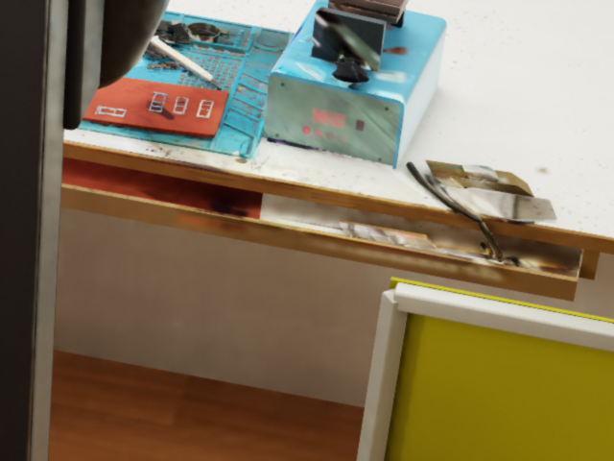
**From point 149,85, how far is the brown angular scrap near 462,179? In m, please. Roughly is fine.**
0.4

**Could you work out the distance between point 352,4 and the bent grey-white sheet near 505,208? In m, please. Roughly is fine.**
0.3

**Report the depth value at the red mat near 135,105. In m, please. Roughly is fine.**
2.7

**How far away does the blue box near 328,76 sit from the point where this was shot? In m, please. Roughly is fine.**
2.7

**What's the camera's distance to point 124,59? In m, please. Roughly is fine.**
2.3

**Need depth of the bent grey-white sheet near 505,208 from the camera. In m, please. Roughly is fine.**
2.6

